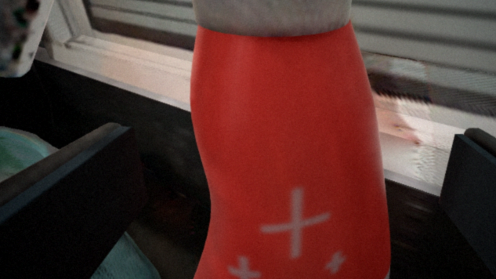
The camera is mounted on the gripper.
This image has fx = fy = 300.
- Side of point (x=18, y=143) with respect to the end effector: left or right?
- left
- would 400 millimetres of forward travel leave the gripper short of point (x=13, y=112)
Return a boolean.
- false
- left or right of the gripper, point (x=1, y=81)?
- left
